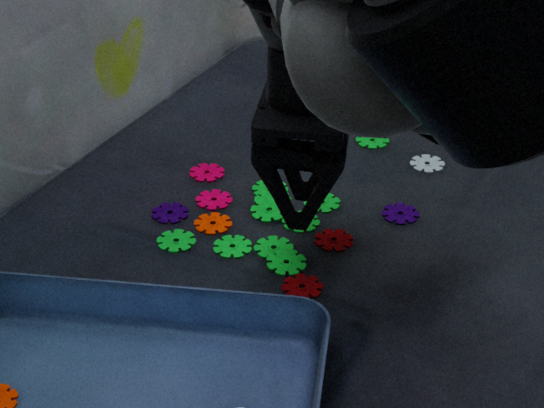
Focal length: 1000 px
Comparing how far the orange snowflake block at 1,405 and the green snowflake block at 280,265 are from the camera, the farther is the green snowflake block.
Between the red snowflake block at 300,279 and the white snowflake block at 417,162, the one lying at greater depth is the white snowflake block.
In camera coordinates, the purple snowflake block at 161,213 has a depth of 86 centimeters.
From where the picture was taken, the surface at 503,79 is about 29 centimeters away.
The straight-line distance between the surface at 543,393 and the orange snowflake block at 1,405 is 36 centimeters.
